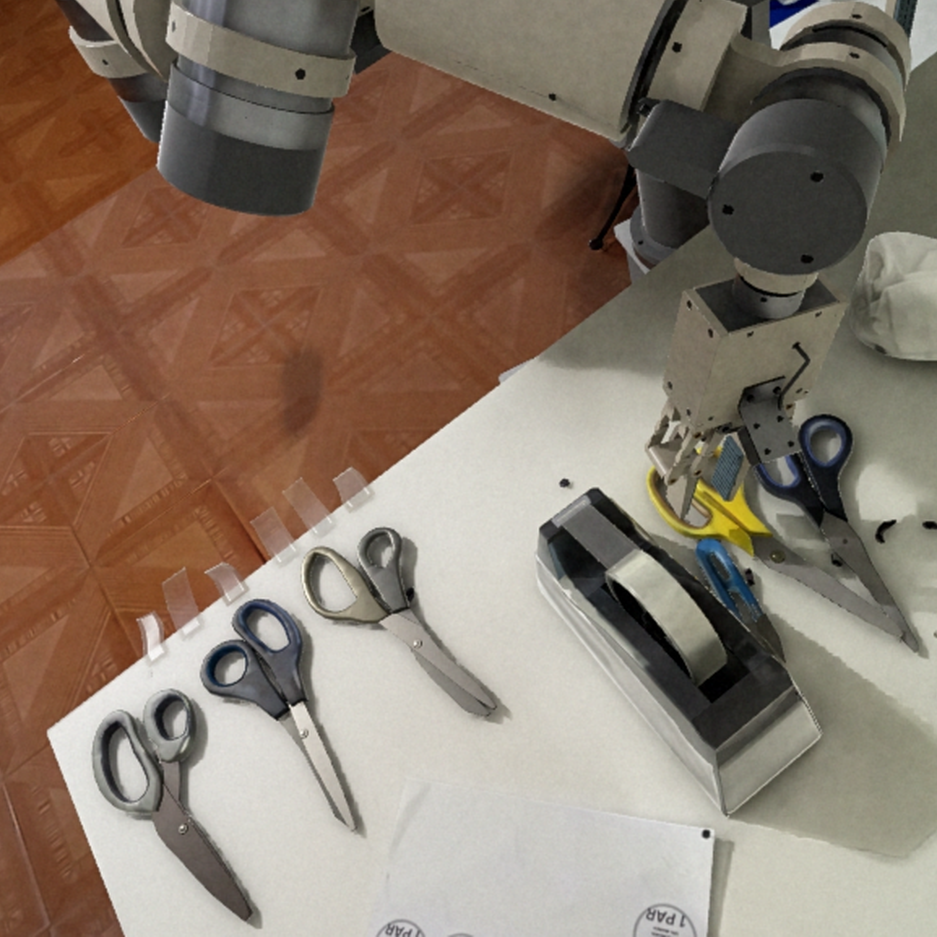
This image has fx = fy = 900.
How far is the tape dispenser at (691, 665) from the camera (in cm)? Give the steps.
Real size ≈ 20.9 cm
Edge pixels: (562, 510), (779, 771)
Size in pixels = √((779 − 562)² + (771 − 510)²) = 339 px
Depth = focal length × real size / size in pixels = 900 × 20.9 / 339 = 55.5 cm
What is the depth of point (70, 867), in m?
1.54
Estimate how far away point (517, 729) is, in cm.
62.0
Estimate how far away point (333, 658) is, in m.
0.68
